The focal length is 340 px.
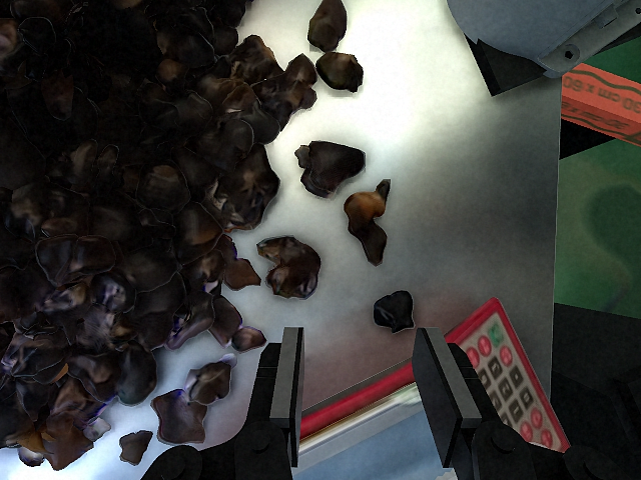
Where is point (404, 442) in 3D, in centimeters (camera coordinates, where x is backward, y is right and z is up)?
(-20.0, 4.9, -11.9)

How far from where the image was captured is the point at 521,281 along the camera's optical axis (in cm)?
32.2

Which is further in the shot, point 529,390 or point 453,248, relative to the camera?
point 453,248

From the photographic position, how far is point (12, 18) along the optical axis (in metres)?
0.193

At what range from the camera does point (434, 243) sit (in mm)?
321

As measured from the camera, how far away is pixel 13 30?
186mm

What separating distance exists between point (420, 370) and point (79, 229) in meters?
0.243

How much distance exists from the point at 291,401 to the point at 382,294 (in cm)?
23.3

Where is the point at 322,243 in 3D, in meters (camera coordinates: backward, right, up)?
(-0.317, 0.001, -0.003)

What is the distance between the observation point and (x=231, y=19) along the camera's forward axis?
0.312 metres

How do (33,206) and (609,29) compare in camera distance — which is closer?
(33,206)

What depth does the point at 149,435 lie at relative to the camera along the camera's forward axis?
30.2 centimetres

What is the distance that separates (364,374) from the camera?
1.027 feet

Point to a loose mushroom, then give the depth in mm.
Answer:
(323, 24), 311 mm

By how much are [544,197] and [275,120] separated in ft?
0.865

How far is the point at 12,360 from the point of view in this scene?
25.8 cm

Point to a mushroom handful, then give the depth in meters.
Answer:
(38, 298), 0.245 meters

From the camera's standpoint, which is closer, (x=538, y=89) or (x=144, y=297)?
(x=144, y=297)

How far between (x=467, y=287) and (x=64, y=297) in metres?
0.329
